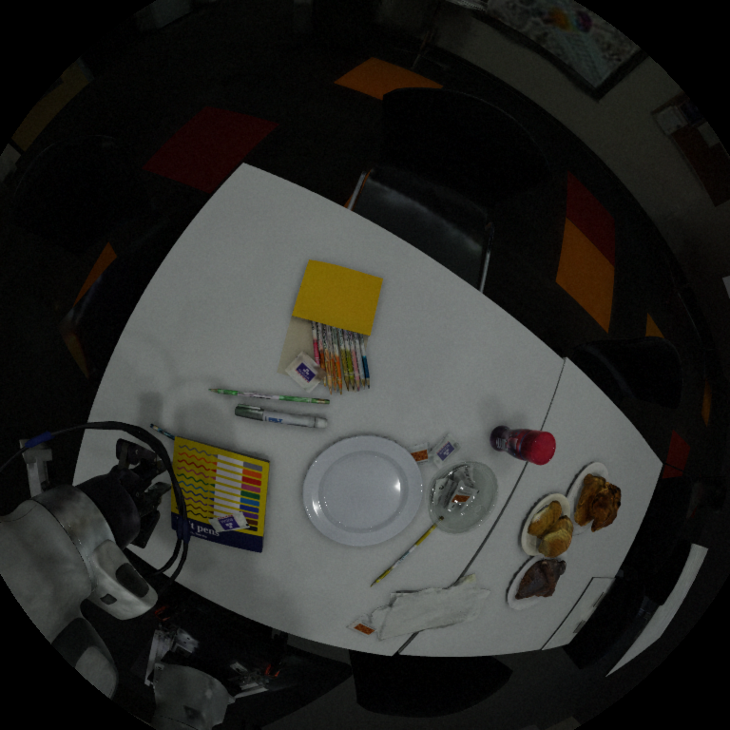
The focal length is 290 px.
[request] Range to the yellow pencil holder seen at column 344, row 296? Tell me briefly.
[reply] About 42.7 centimetres from the camera.
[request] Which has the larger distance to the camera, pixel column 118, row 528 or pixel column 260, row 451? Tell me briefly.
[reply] It would be pixel column 260, row 451.
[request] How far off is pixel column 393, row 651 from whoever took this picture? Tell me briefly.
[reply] Looks like 40.8 centimetres.
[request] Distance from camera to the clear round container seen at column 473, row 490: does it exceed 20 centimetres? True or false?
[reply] True
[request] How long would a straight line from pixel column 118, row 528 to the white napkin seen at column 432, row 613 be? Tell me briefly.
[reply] Looks like 57.2 centimetres.
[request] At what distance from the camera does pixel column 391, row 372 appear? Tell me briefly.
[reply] Looks like 44.4 centimetres.
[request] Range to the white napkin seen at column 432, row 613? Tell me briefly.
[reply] 42.5 centimetres from the camera.
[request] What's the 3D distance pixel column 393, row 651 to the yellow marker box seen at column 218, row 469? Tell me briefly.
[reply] It's about 54.9 centimetres.
